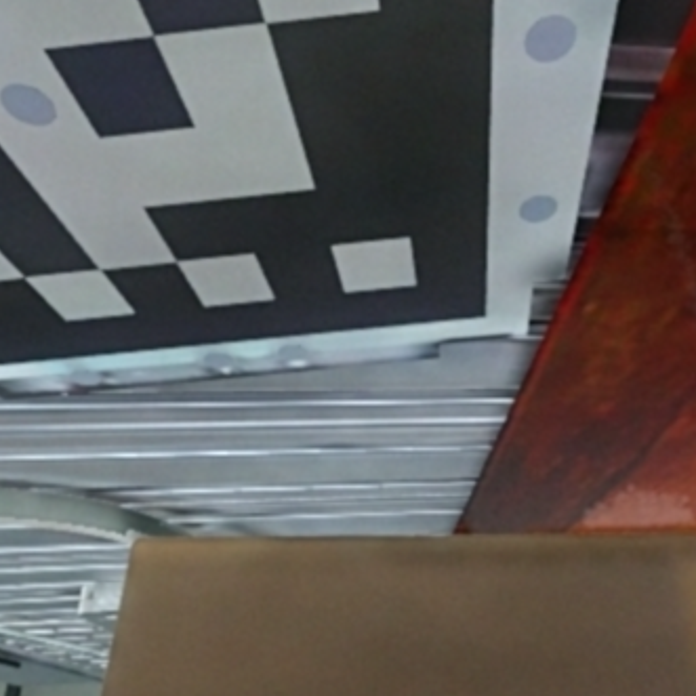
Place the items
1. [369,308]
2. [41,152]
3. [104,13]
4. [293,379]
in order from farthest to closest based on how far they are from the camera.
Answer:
[293,379]
[369,308]
[41,152]
[104,13]

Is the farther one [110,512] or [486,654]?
[110,512]

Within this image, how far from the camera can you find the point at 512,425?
0.758 feet

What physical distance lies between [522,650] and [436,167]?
0.089 meters

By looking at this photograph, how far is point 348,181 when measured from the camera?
0.126 metres

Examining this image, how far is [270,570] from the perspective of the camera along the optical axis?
0.214ft

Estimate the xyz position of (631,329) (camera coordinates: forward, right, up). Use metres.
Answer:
(0.177, 0.080, 0.005)

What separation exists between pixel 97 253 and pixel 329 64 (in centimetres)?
6.7

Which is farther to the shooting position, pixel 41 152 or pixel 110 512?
pixel 110 512

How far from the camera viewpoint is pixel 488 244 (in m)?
0.141

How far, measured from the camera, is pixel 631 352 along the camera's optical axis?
0.617ft

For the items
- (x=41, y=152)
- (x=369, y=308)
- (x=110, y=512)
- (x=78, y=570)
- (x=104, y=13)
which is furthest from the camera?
(x=78, y=570)

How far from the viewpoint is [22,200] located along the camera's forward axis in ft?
0.430

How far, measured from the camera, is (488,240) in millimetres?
140

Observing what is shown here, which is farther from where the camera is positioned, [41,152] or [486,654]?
[41,152]

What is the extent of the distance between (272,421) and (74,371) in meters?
0.065

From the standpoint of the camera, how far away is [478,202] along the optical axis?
0.427 ft

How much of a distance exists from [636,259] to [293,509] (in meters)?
0.206

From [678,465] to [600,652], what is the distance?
24.5cm

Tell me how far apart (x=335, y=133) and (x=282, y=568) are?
0.078 meters

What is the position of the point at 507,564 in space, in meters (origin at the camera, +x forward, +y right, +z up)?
(0.063, 0.016, -0.021)

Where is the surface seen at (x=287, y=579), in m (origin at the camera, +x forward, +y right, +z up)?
(0.065, -0.006, -0.023)

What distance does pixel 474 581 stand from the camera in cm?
6.2
